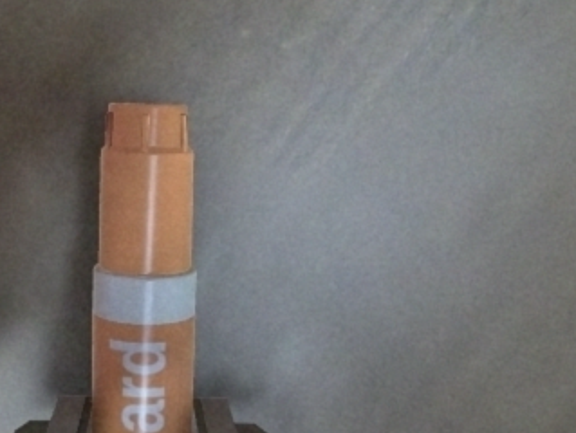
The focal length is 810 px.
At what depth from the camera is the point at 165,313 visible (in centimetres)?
13.4

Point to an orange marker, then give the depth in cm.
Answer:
(125,406), 13.5 cm

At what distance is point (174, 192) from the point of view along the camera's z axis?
0.13 metres

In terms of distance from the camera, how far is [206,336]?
0.545 feet

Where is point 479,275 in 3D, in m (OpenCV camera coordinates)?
(0.038, 0.012, 0.173)

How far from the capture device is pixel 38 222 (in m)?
0.16

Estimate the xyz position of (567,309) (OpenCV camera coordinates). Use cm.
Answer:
(5.7, 2.0, 17.7)

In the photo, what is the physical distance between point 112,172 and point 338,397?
0.237 feet

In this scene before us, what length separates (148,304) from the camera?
0.436 ft

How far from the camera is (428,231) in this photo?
170 mm

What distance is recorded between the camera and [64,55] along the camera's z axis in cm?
15.4

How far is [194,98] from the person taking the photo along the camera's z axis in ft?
0.52
